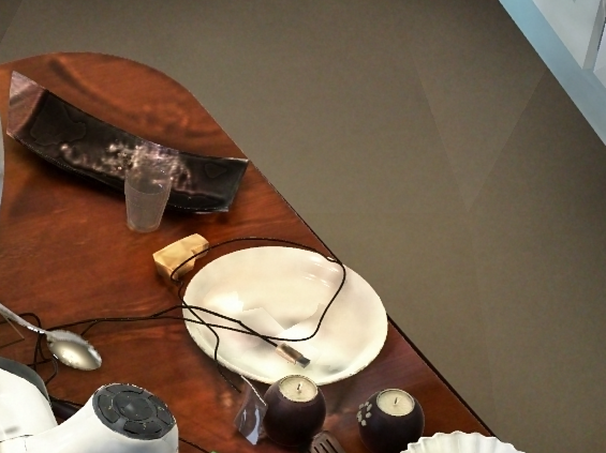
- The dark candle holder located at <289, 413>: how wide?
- 0.06 m
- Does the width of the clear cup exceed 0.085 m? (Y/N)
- N
